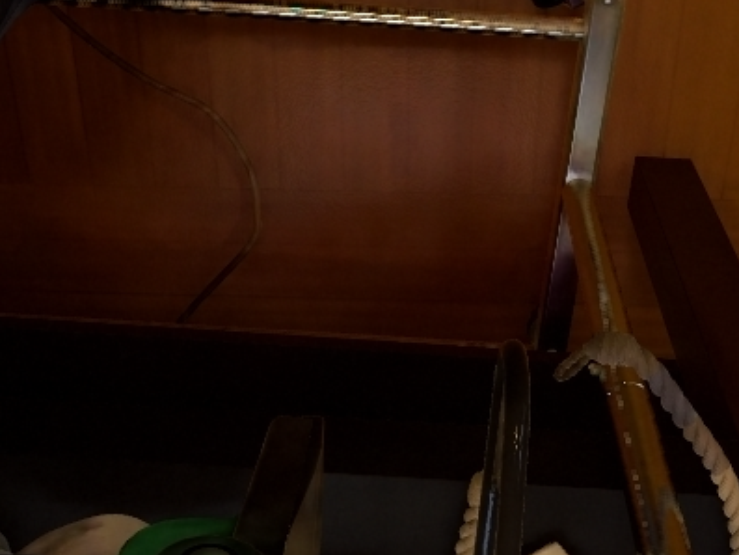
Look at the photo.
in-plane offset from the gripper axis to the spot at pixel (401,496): 1.7in to the left / 7.8in down
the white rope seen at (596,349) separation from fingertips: 13.8in
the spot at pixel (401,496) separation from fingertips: 16.5in
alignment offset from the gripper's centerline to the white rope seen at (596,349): 2.0in to the right / 4.0in down
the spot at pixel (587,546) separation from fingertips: 17.4in
